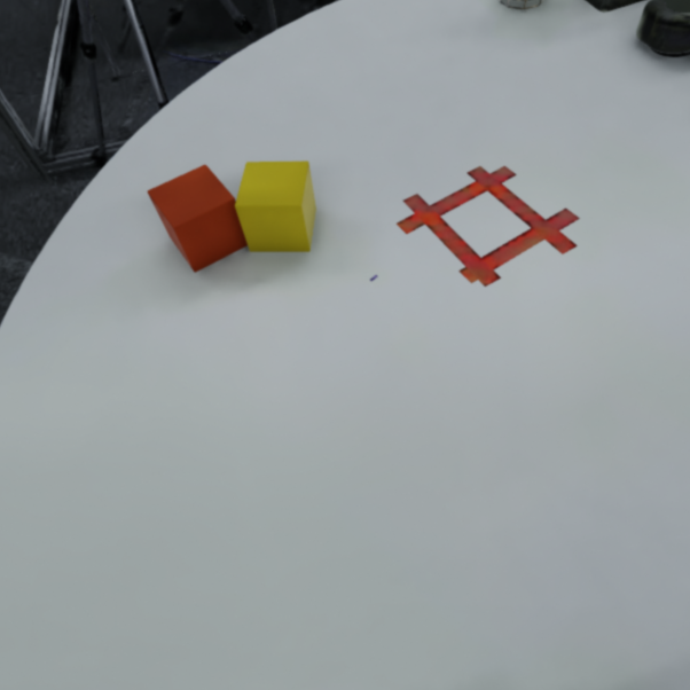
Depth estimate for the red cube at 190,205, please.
Approx. 0.382 metres.
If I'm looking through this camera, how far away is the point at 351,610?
Approx. 0.277 metres.
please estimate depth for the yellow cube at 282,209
Approx. 0.379 metres.
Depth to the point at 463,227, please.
Approx. 0.419 metres.
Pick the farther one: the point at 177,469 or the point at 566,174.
The point at 566,174.
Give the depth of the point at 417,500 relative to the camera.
Approx. 0.305 metres.
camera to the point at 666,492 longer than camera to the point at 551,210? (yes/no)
No.
